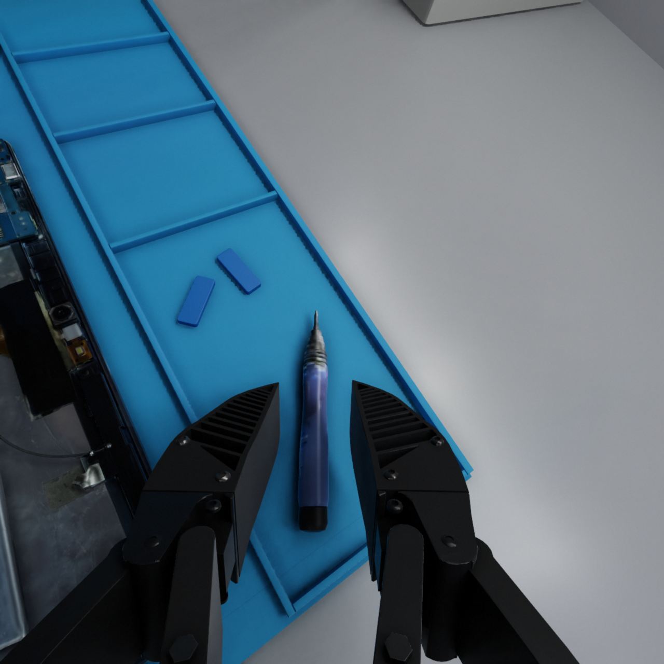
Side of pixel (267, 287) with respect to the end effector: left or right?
Left.
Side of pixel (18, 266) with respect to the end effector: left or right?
Left.
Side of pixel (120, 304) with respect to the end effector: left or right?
Left.
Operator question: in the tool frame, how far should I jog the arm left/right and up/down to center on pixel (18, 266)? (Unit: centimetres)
Left by 12.8cm; up by 5.2cm.
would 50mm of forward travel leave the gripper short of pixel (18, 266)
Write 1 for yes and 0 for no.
0
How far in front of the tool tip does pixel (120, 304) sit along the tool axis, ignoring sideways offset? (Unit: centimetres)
About 3.5cm.
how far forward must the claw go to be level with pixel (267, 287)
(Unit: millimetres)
About 56mm.
